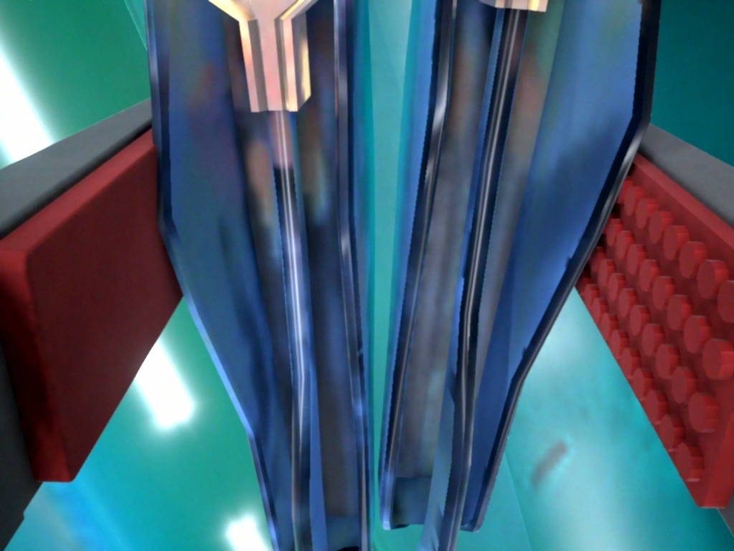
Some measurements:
[request] How far does the camera sit from the dark blue cable connector @ x=495, y=112?
[reply] 8.7 cm
[request] How far does the camera sit from the surface at x=444, y=326?
[reply] 11.2 cm
[request] How far does the camera sit from the surface at x=515, y=44?
[reply] 8.3 cm
[request] How far does the camera sit from the surface at x=414, y=353?
[reply] 11.4 cm
[request] How far does the camera sit from the surface at x=611, y=231?
[reply] 7.8 cm
[request] How far does the camera sit from the surface at x=442, y=352?
[reply] 11.4 cm
